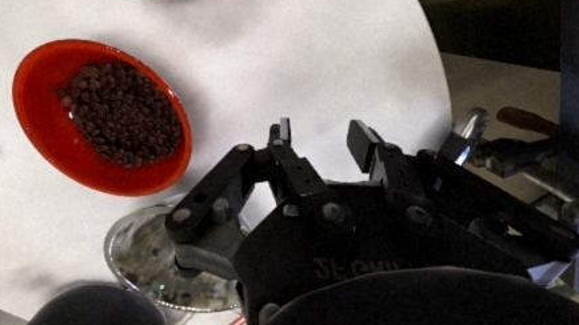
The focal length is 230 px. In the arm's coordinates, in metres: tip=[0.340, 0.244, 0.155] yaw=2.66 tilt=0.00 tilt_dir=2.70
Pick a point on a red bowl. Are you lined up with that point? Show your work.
Red bowl: pixel (52, 133)
Where the gripper would land: (304, 93)
Offset right in the image ≈ -0.263 m
Offset up in the image ≈ -0.037 m
Image right, in the arm's axes = (cos(yaw), sin(yaw)) = (cos(2.66), sin(2.66)) = (-0.886, 0.463)
Image up, in the arm's axes = (-sin(yaw), cos(yaw)) = (-0.463, -0.886)
Move = offset right × image right + offset up × image up = -0.263 × (-0.886, 0.463) + (-0.037) × (-0.463, -0.886) = (0.250, -0.089) m
New position = tip + move = (0.340, 0.244) + (0.250, -0.089) = (0.590, 0.155) m
Distance to move = √(0.250² + (-0.089)²) = 0.265 m
Lined up (within 0.02 m)? 0.265 ≥ 0.02, so no
